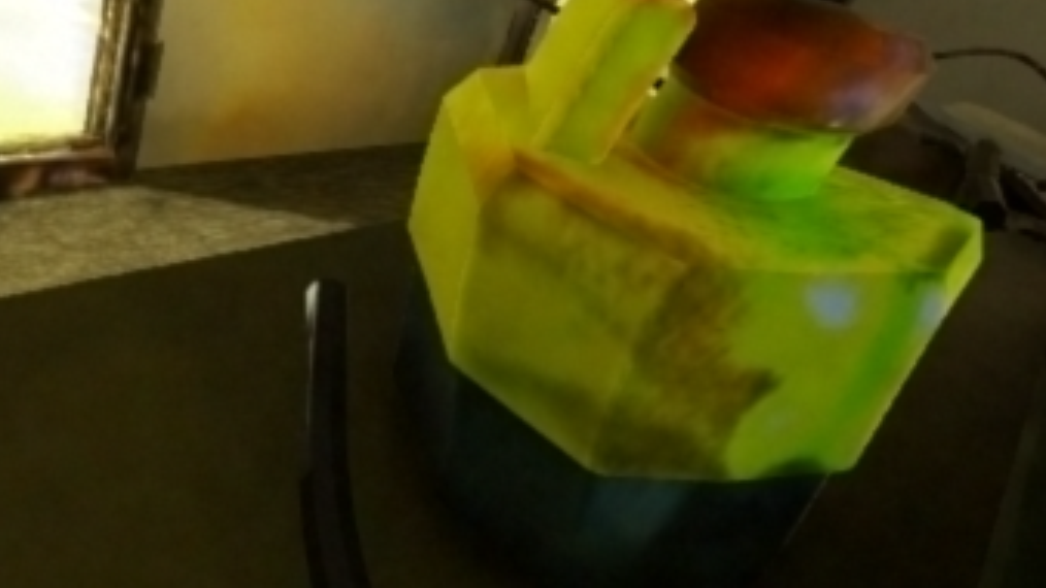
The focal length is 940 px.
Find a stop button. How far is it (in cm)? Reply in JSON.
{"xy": [750, 323], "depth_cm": 11.4}
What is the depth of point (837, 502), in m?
0.196
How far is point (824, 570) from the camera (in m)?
0.174
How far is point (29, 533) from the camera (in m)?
0.122
